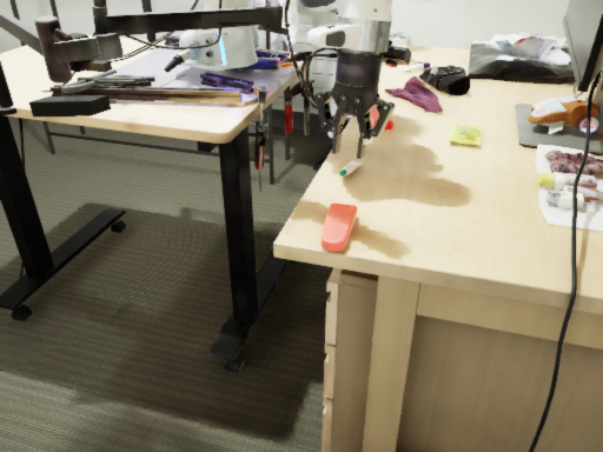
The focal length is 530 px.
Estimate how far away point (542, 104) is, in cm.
109.4
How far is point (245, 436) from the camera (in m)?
1.37
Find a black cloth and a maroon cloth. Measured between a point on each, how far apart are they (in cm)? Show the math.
Black cloth: at (445, 84), depth ≈ 128.7 cm
Maroon cloth: at (421, 98), depth ≈ 125.5 cm
Offset across the image ≈ 8.0 cm
Depth offset = 128.7 − 125.5 = 3.2 cm
Distance = √(offset across the image² + depth offset²) = √(8.0² + 3.2²) = 8.6 cm
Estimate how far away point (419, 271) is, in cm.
71.2
